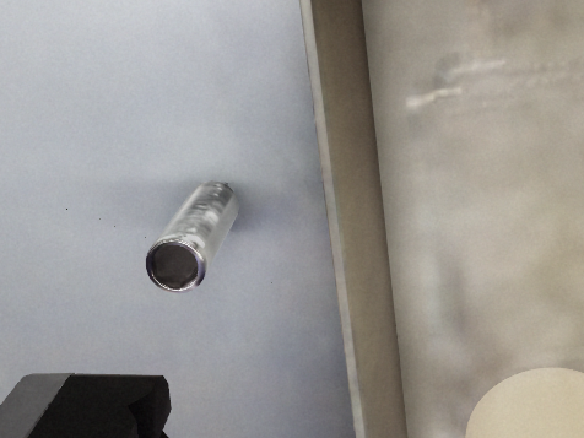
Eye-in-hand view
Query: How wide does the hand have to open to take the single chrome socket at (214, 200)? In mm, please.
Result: That'd be about 17 mm.
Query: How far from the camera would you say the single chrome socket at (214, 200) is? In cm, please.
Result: The depth is 25.7 cm.
